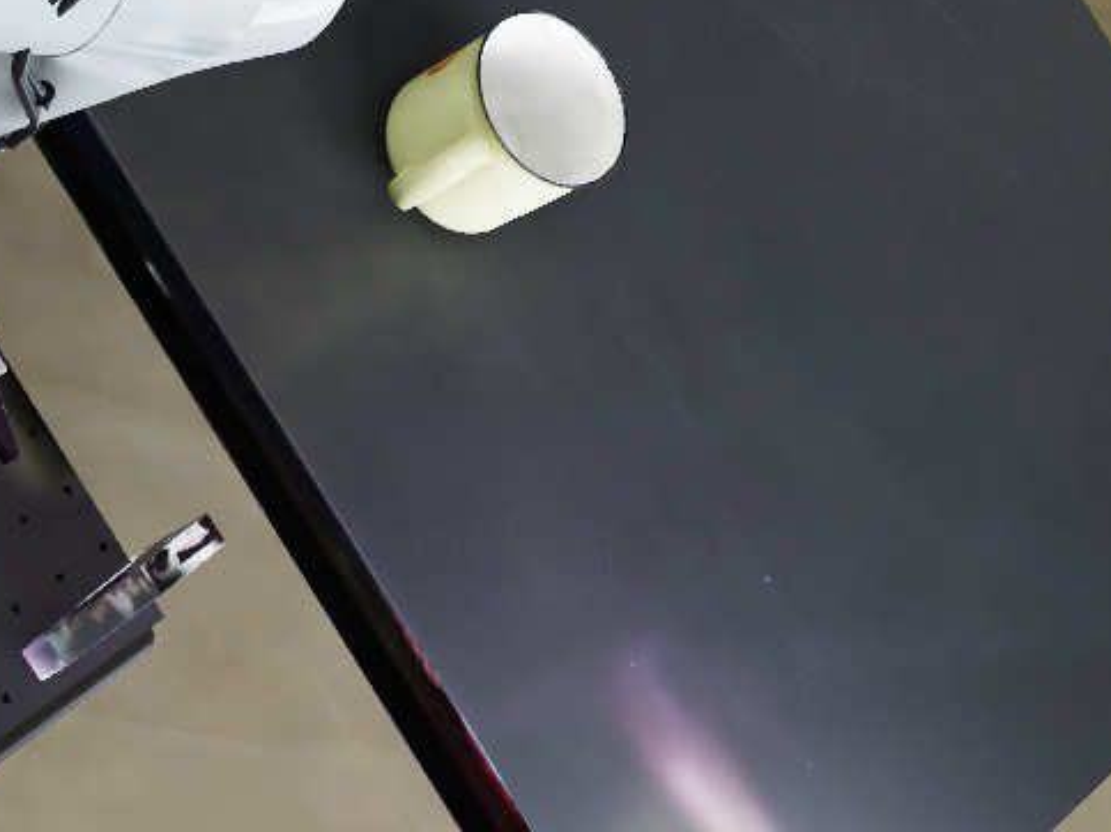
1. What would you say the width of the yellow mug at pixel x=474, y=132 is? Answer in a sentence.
It's about 12 centimetres across.
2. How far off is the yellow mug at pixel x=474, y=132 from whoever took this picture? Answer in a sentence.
The camera is 250 centimetres from the yellow mug at pixel x=474, y=132.
